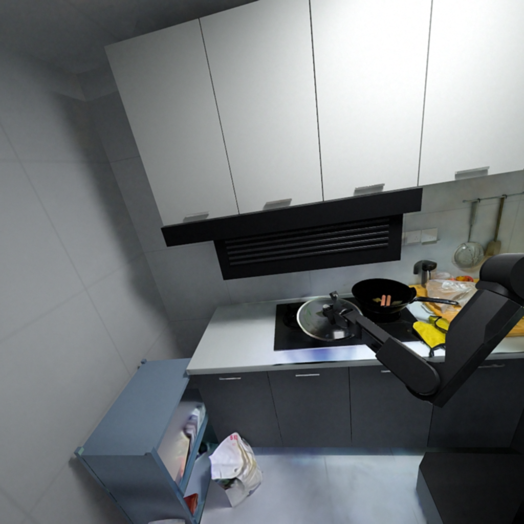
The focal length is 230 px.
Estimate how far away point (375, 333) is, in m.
0.776
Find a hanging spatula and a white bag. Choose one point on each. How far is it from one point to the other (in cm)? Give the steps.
Hanging spatula: pixel (491, 249), depth ≈ 138.8 cm
White bag: pixel (232, 477), depth ≈ 120.0 cm
Offset in the image plane ≈ 195.3 cm
Depth offset = 138.8 - 120.0 = 18.8 cm
Straight-line distance = √(offset in the image plane² + depth offset²) = √(195.3² + 18.8²) = 196.2 cm
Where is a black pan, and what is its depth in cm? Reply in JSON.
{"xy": [361, 290], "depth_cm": 143.9}
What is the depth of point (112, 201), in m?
1.406
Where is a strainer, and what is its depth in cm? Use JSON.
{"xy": [464, 256], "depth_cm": 140.1}
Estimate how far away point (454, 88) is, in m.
0.851
